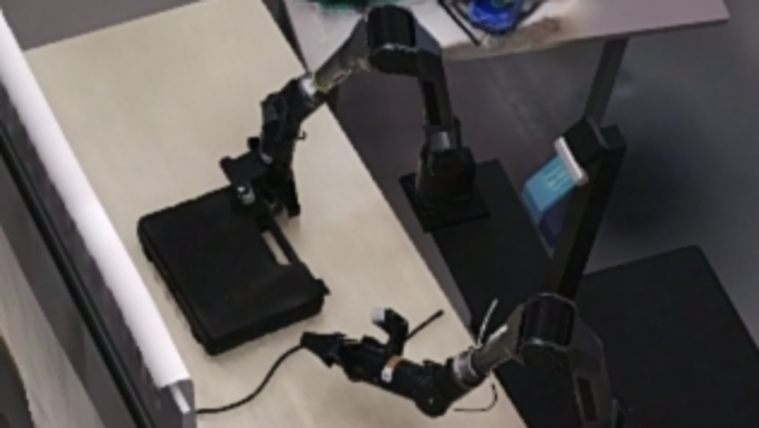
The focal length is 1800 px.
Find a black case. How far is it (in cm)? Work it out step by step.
Location: (236, 256)
Edge pixels: (173, 299), (283, 233)
Size in the image = sqrt((283 - 173)^2 + (299 - 233)^2) = 128 px
Physical size: about 22.2 cm
Depth = focal length * physical size / size in the image = 1800 * 22.2 / 128 = 312.2 cm
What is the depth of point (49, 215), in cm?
184.5
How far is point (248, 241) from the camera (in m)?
2.984
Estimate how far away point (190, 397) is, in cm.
181.9
